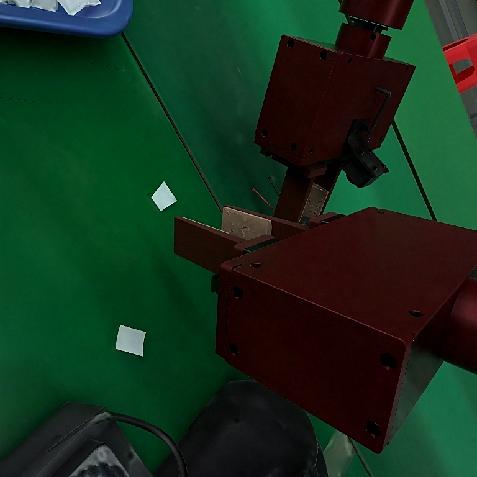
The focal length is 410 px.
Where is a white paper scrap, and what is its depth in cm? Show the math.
Location: (165, 194)
Edge pixels: (157, 189), (168, 206)
Size in pixels = sqrt((168 - 157)**2 + (206 - 189)**2) = 20 px
True size ~ 1.5 cm
Depth = focal length * true size / size in pixels = 410 * 1.5 / 20 = 30.8 cm
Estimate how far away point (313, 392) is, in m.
0.142
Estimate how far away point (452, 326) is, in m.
0.159
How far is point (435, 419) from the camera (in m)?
0.542
